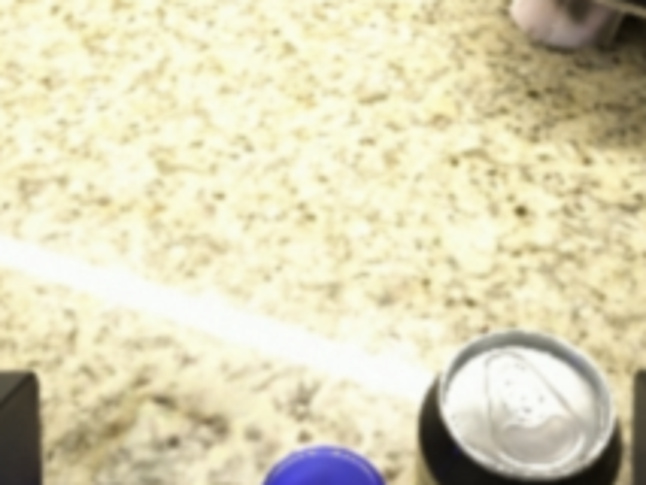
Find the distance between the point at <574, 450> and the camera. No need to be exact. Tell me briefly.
0.30 metres from the camera.
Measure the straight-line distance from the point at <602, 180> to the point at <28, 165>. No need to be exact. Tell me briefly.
About 0.33 metres apart.
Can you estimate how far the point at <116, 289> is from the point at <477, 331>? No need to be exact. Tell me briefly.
It's about 0.18 metres.
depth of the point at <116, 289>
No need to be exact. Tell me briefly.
Approximately 0.50 metres.
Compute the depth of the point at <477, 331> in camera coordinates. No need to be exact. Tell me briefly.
I'd say 0.48 metres.
